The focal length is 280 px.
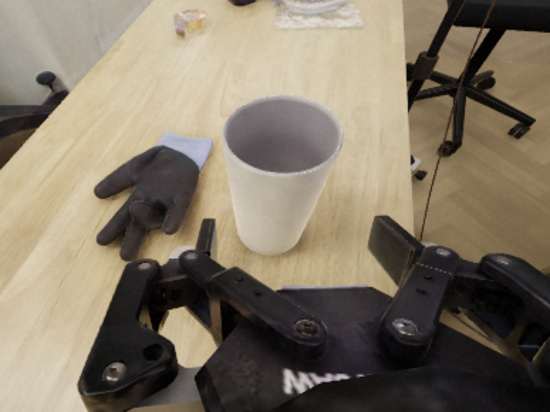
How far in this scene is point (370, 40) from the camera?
56.8 centimetres

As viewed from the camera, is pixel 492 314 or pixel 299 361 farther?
pixel 492 314

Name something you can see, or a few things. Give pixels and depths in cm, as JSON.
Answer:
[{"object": "black glove", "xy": [155, 201], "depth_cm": 30.5}, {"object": "white mug", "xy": [269, 169], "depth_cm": 28.9}]

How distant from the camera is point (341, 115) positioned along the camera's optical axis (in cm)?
43.8

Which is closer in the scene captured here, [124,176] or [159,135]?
[124,176]

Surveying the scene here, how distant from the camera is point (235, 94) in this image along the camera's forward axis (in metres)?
0.454

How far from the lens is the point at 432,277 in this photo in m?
0.099

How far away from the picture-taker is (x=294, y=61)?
51.7 cm

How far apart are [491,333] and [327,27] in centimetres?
60.1

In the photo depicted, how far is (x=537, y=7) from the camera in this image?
1.144 meters

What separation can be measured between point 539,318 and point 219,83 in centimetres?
46.9

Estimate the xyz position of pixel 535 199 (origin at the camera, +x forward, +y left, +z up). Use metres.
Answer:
(1.318, -0.965, 0.001)

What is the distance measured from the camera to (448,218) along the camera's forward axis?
4.019 ft

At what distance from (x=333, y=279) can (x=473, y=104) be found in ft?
5.699

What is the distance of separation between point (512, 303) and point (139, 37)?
2.167ft

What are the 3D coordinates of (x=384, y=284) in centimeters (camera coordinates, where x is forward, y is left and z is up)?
(28.6, -9.7, -7.8)

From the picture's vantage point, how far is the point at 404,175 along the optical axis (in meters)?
0.376

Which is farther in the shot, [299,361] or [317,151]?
[317,151]
